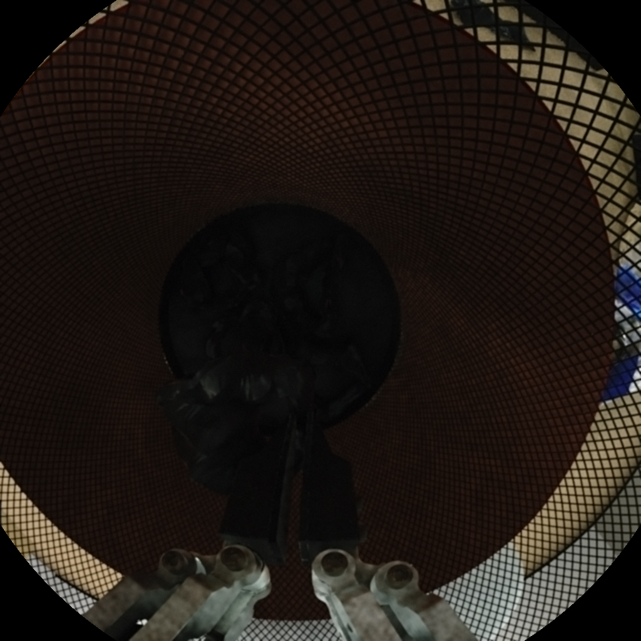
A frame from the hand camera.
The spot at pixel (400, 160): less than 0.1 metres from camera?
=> Yes
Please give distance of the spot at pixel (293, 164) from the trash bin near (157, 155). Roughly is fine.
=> They're about 0.05 metres apart.
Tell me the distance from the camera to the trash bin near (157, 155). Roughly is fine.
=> Estimated at 0.06 metres.
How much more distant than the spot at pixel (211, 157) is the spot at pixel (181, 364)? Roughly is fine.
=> It's 0.11 metres farther away.
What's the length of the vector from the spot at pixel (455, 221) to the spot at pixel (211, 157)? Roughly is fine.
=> The distance is about 0.09 metres.
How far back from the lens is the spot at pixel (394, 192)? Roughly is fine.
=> Maybe 0.08 metres.
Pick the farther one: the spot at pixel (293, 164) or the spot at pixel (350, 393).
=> The spot at pixel (350, 393) is the farther one.
